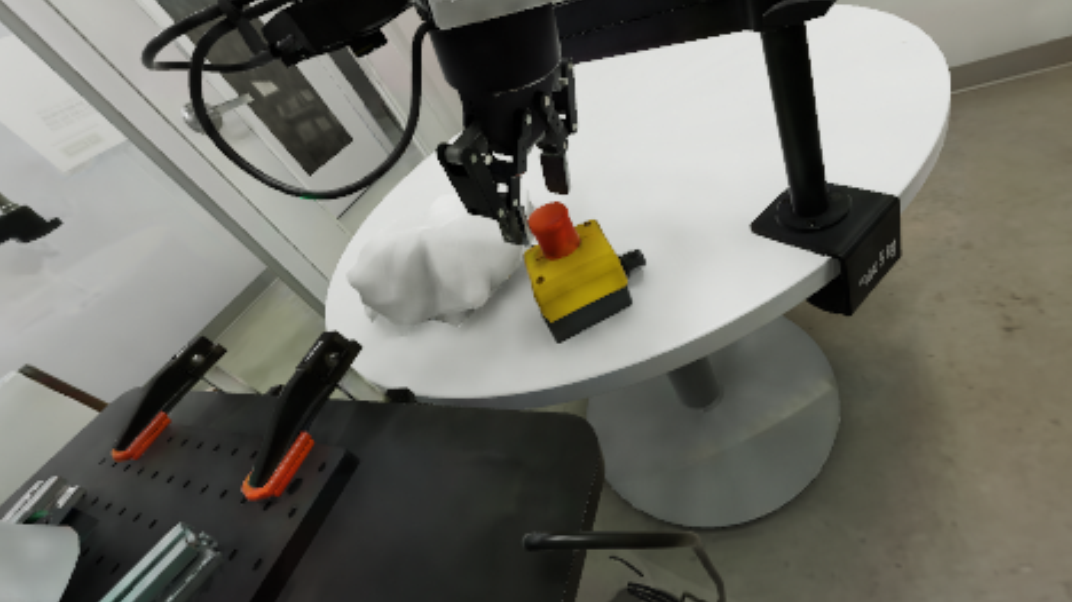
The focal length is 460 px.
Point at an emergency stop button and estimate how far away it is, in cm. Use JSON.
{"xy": [569, 257], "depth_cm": 38.0}
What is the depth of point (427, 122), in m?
1.975
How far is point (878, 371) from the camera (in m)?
0.971
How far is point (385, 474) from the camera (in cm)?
26.7
